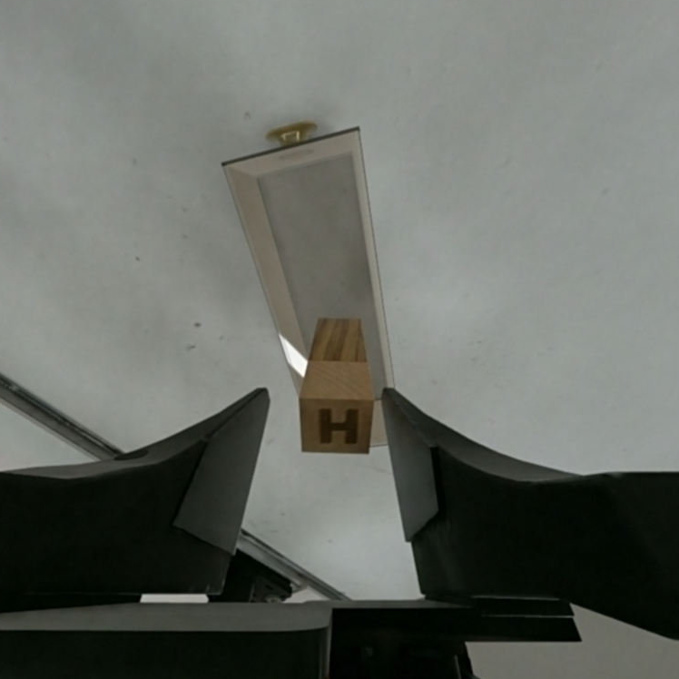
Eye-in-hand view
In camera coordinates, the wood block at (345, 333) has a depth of 161 millimeters.
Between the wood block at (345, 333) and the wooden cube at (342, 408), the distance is 62 millimeters.
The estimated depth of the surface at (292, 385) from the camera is 284 millimeters.
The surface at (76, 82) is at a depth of 182 millimeters.
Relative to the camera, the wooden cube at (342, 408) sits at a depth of 107 millimeters.
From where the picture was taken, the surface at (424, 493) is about 80 millimeters away.
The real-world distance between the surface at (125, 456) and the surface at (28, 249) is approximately 287 millimeters.
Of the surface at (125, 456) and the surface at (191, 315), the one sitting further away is the surface at (191, 315).
